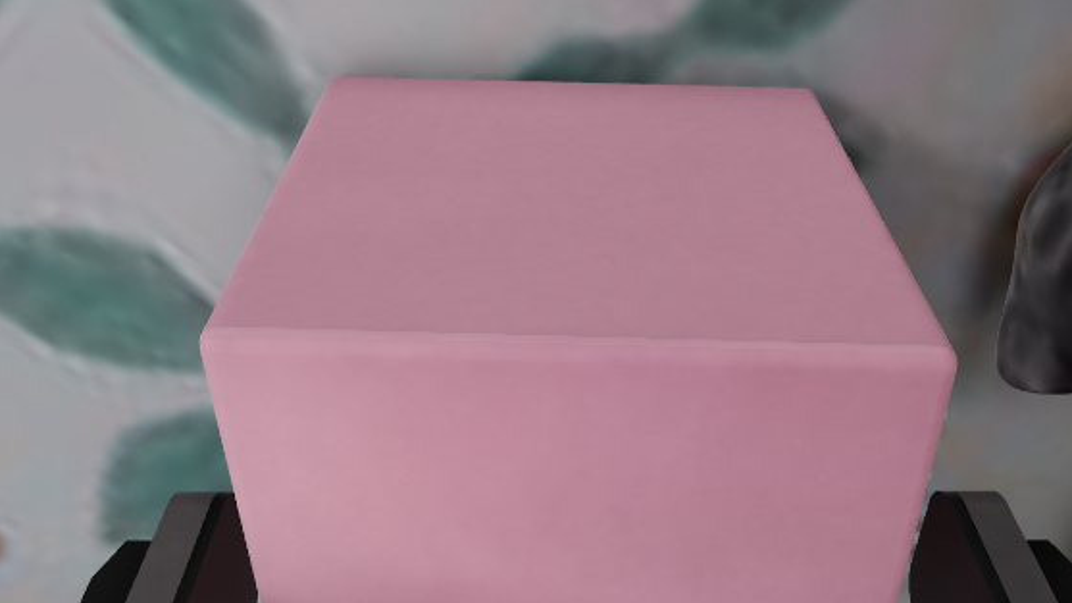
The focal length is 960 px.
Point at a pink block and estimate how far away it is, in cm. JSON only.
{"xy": [605, 550], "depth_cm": 9.9}
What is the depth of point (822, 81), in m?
0.138
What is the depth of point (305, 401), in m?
0.089
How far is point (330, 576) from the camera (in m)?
0.102
